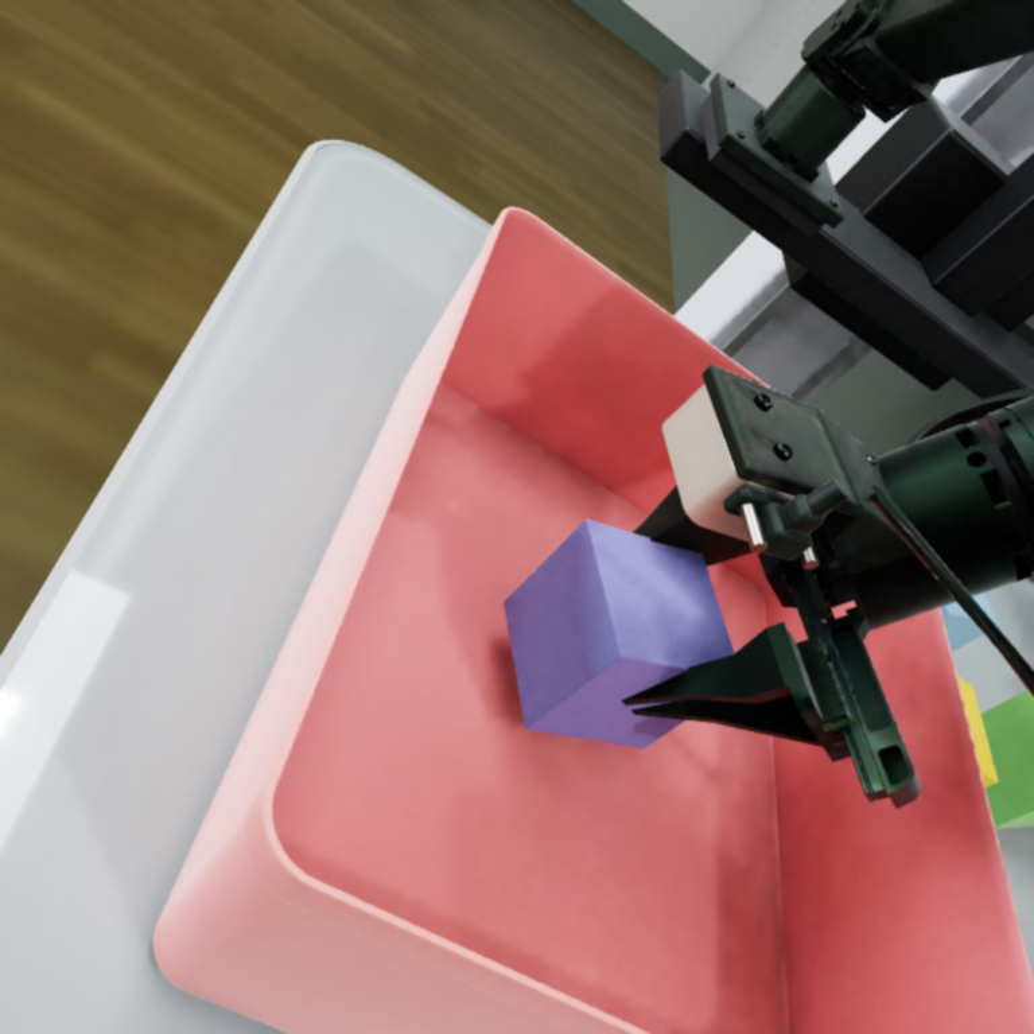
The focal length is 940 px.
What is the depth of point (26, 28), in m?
1.704
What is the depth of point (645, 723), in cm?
36.4
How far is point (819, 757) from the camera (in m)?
0.432
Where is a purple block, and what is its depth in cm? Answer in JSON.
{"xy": [595, 611], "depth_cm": 33.5}
